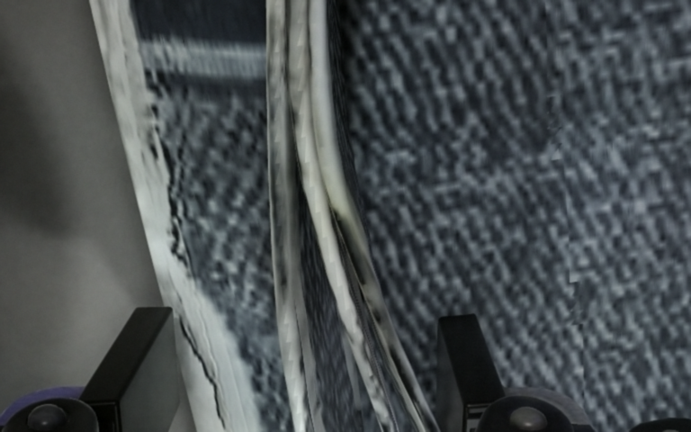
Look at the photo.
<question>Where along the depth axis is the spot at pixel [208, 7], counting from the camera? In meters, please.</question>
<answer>0.135 m from the camera.</answer>
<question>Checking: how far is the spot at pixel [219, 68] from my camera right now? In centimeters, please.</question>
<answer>Approximately 13.8 cm.</answer>
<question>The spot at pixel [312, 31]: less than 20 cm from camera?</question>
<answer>yes</answer>
